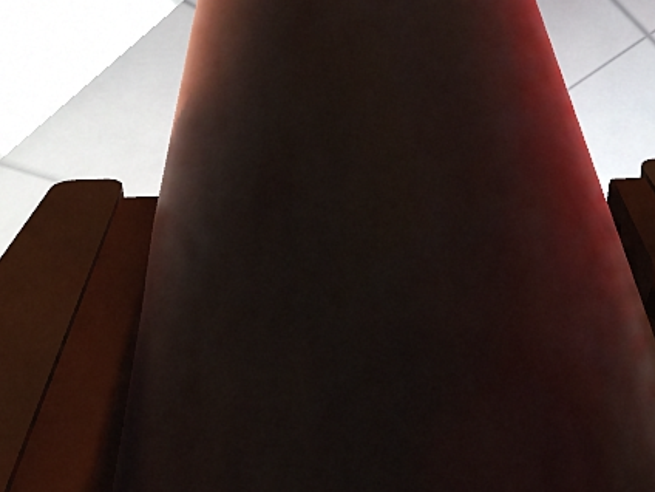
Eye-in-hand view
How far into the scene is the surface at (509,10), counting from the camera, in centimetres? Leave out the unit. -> 6.4
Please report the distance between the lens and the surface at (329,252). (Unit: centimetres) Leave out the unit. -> 4.6
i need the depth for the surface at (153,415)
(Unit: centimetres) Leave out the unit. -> 4.5
